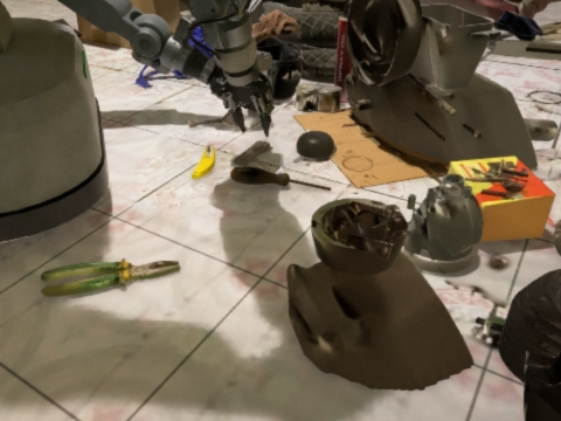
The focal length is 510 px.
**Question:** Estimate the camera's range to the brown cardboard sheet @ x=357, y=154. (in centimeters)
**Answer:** 105

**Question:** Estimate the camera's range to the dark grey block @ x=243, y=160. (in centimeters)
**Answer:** 102

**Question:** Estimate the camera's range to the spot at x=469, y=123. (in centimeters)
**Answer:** 95

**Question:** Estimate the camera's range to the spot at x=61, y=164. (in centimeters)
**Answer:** 74

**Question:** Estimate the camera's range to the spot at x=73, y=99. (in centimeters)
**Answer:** 75

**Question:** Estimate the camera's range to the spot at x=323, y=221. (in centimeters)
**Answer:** 60

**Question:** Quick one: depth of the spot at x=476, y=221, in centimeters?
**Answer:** 72

